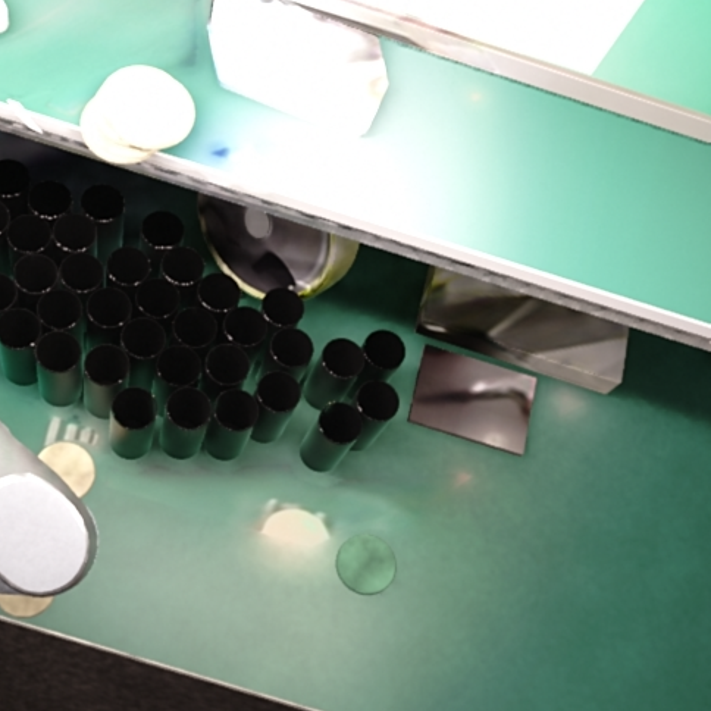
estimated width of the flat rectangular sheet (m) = 0.16
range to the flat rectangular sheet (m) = 1.38
